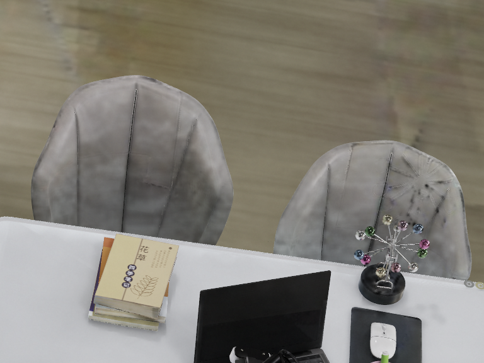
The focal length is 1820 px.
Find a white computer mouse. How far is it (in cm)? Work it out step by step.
Location: (385, 341)
Endpoints: (370, 340), (395, 341)
Apparent span = sqrt((395 - 370)^2 + (341 - 340)^2) = 25 px
Actual span ≈ 5.5 cm
Depth = focal length * actual span / apparent span = 1820 * 5.5 / 25 = 400.4 cm
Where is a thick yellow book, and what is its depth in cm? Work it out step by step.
Location: (141, 268)
Endpoints: (105, 264), (167, 284)
Apparent span = sqrt((167 - 105)^2 + (284 - 264)^2) = 65 px
Actual span ≈ 14.2 cm
Depth = focal length * actual span / apparent span = 1820 * 14.2 / 65 = 397.6 cm
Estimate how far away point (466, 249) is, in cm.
416.9
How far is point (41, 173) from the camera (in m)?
4.168
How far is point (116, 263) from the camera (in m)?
3.915
